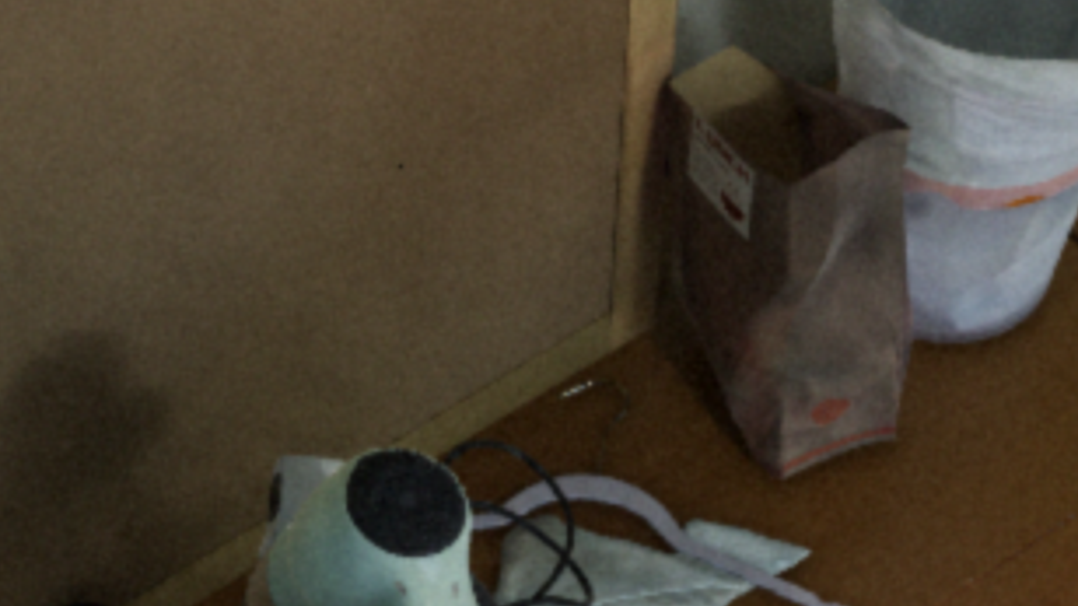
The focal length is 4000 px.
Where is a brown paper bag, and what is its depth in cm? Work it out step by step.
Position in the image: (764, 155)
Edge pixels: (787, 77), (795, 472)
Size in pixels = sqrt((795 - 787)^2 + (472 - 77)^2) = 395 px
Physical size ≈ 27.4 cm
Depth = focal length * physical size / size in pixels = 4000 * 27.4 / 395 = 277.5 cm
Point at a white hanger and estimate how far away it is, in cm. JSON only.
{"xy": [624, 499], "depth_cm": 276.9}
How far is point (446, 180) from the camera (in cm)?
259.2
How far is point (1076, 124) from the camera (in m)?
2.66
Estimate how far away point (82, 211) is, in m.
2.37
